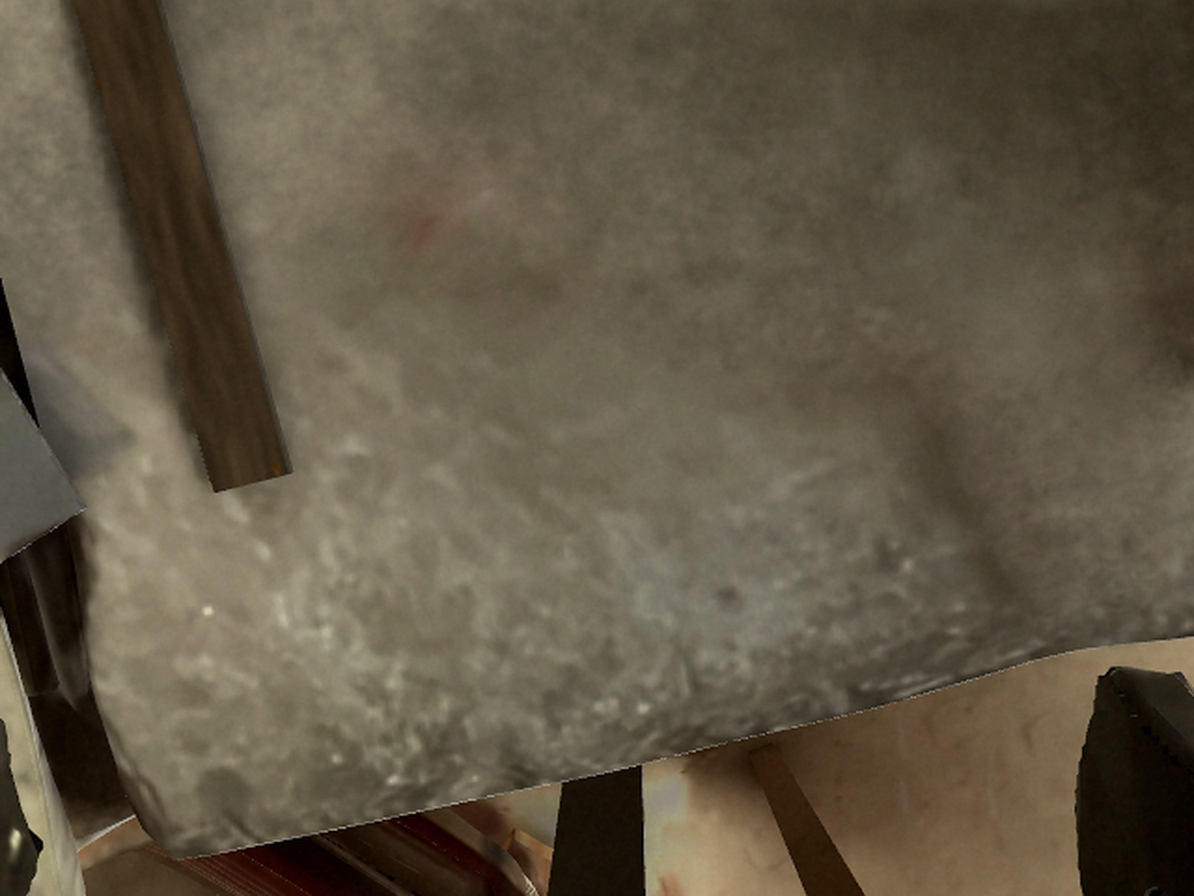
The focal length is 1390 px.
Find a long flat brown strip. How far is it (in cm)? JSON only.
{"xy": [236, 374], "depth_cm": 36.3}
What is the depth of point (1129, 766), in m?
0.085
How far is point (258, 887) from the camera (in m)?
0.919
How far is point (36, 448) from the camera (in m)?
0.356
